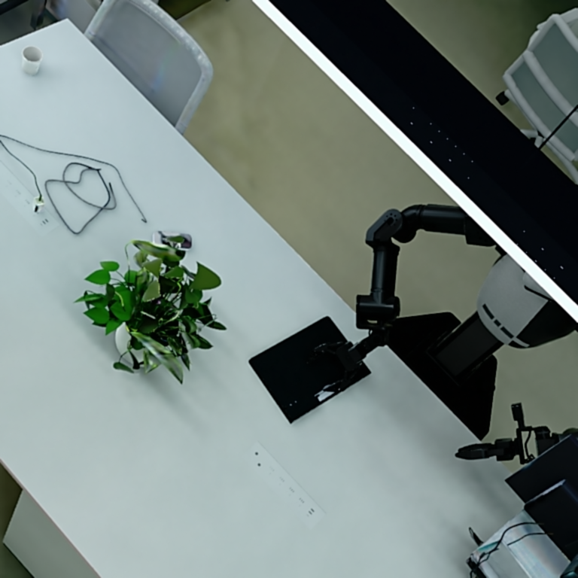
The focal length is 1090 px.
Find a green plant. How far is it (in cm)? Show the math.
Pixel: (156, 318)
Edges: (116, 345), (203, 264)
Apparent span = sqrt((203 - 116)^2 + (345 - 264)^2) = 119 px
True span: about 35.8 cm
Distance = focal length * true span / apparent span = 1090 * 35.8 / 119 = 327.9 cm
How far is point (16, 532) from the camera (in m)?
3.396
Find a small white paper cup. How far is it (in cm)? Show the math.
Pixel: (32, 63)
Edges: (32, 46), (32, 74)
Apparent span = 74 - 46 = 28 px
True span: about 9.1 cm
Distance = focal length * true span / apparent span = 1090 * 9.1 / 28 = 354.2 cm
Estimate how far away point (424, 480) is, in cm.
338.1
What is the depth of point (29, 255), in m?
3.290
